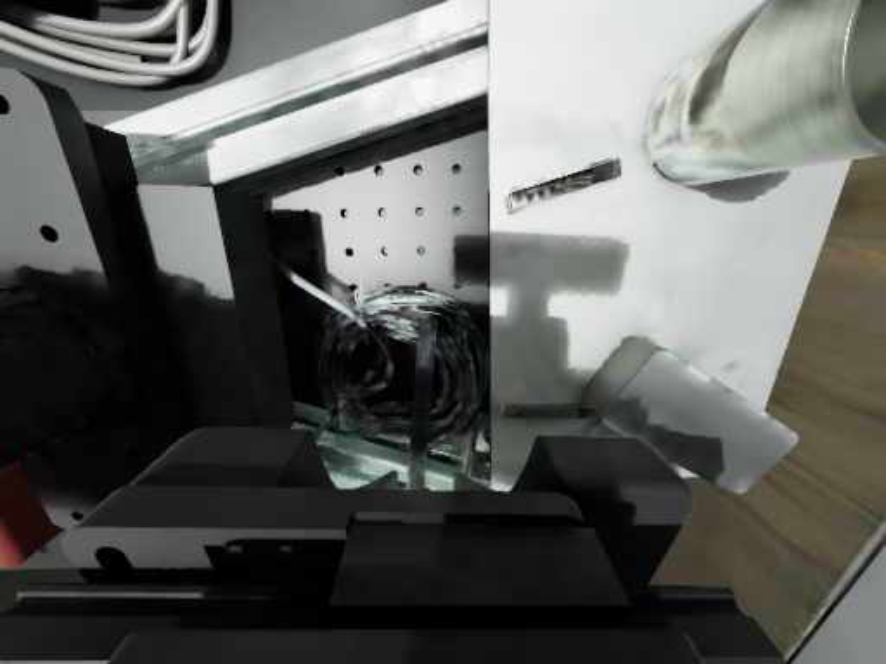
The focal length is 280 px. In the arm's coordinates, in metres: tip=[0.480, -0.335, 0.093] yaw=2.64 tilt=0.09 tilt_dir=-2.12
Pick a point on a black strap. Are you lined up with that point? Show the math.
Black strap: at (417, 431)
Where the gripper would land: (428, 412)
Error right in the image ≈ -0.007 m
Error up in the image ≈ -0.015 m
Image right, in the arm's axes = (cos(yaw), sin(yaw)) = (cos(2.64), sin(2.64)) = (-0.877, 0.481)
Image up, in the arm's axes = (-sin(yaw), cos(yaw)) = (-0.481, -0.877)
Move = error right * image right + error up * image up = -0.007 * (-0.877, 0.481) + (-0.015) * (-0.481, -0.877) = (0.013, 0.010) m
Target = tip + move = (0.480, -0.335) + (0.013, 0.010) = (0.493, -0.325) m
Distance to move = sqrt(0.013^2 + 0.010^2) = 0.016 m
Lined up (within 0.02 m)? 0.016 < 0.02, so yes
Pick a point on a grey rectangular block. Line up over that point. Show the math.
Grey rectangular block: at (698, 427)
Where the gripper would land: (428, 412)
Error right in the image ≈ 0.159 m
Error up in the image ≈ 0.019 m, ignoring height (the point only appears below the landing spot because of the viewpoint)
Image right, in the arm's axes = (cos(yaw), sin(yaw)) = (cos(2.64), sin(2.64)) = (-0.877, 0.481)
Image up, in the arm's axes = (-sin(yaw), cos(yaw)) = (-0.481, -0.877)
Move = error right * image right + error up * image up = 0.159 * (-0.877, 0.481) + 0.019 * (-0.481, -0.877) = (-0.149, 0.060) m
Target = tip + move = (0.480, -0.335) + (-0.149, 0.060) = (0.331, -0.275) m
Distance to move = sqrt((-0.149)^2 + 0.060^2) = 0.161 m
Already lined up (within 0.02 m)? 0.161 >= 0.02, so no
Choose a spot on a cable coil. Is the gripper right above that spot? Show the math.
Cable coil: at (85, 31)
Where the gripper would land: (428, 412)
Error right in the image ≈ -0.199 m
Error up in the image ≈ 0.218 m
Image right, in the arm's axes = (cos(yaw), sin(yaw)) = (cos(2.64), sin(2.64)) = (-0.877, 0.481)
Image up, in the arm's axes = (-sin(yaw), cos(yaw)) = (-0.481, -0.877)
Move = error right * image right + error up * image up = -0.199 * (-0.877, 0.481) + 0.218 * (-0.481, -0.877) = (0.070, -0.287) m
Target = tip + move = (0.480, -0.335) + (0.070, -0.287) = (0.550, -0.622) m
Distance to move = sqrt(0.070^2 + (-0.287)^2) = 0.295 m
Lined up (within 0.02 m)? 0.295 >= 0.02, so no
